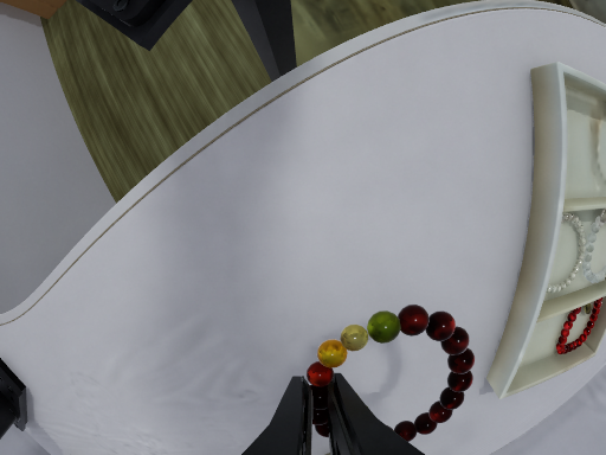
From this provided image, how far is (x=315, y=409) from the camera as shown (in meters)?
0.087

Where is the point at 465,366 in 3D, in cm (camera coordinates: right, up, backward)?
(5.7, -4.9, -7.9)

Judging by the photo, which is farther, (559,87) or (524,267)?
(524,267)

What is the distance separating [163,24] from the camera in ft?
0.349

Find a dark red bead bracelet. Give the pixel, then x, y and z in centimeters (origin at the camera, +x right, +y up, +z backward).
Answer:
[384,331], at (2.4, -3.1, -7.8)

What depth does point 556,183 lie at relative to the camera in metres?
0.111

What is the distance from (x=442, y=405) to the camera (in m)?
0.089

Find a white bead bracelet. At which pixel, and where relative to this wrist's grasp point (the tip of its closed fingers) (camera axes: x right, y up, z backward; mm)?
(572, 218), offset (174, 66, -36)

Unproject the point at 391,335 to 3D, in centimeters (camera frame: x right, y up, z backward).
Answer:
(2.7, -3.3, -7.8)

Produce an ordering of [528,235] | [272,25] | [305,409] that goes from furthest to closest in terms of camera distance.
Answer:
[272,25], [528,235], [305,409]

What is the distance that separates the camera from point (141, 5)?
89 mm

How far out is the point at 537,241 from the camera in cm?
13.0

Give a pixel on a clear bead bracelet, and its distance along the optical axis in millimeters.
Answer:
(587, 275), 139 millimeters

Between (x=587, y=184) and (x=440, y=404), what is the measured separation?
0.184 m

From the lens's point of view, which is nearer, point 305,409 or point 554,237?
point 305,409

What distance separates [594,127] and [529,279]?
0.413 feet

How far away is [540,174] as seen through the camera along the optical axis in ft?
0.408

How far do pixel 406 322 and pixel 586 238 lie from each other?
195 millimetres

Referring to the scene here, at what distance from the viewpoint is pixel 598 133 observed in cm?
11.7

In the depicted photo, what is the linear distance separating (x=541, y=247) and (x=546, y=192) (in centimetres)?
3.2
